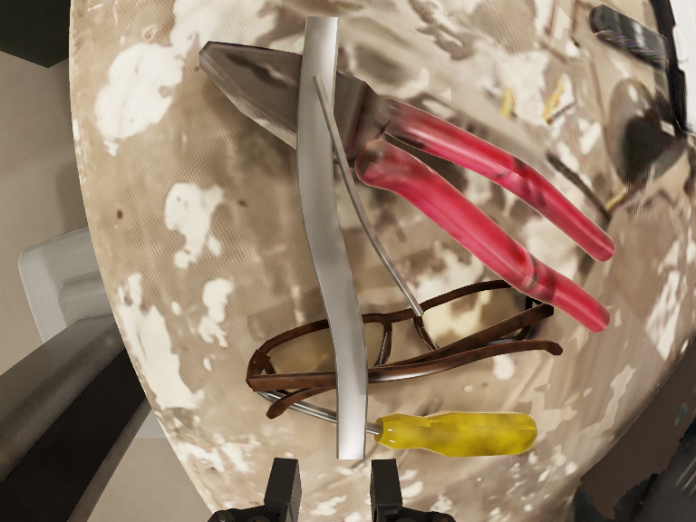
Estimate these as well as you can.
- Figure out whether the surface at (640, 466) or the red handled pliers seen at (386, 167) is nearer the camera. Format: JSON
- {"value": "red handled pliers seen at (386, 167)"}
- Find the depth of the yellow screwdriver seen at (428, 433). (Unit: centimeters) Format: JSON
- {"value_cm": 14.8}
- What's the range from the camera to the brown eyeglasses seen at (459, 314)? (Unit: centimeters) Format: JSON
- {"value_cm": 15.5}
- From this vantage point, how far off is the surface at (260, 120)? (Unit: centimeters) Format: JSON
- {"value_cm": 11.5}
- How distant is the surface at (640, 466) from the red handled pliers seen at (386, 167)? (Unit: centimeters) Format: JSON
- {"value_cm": 26.9}
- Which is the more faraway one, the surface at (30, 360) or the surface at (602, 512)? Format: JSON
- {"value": "surface at (30, 360)"}
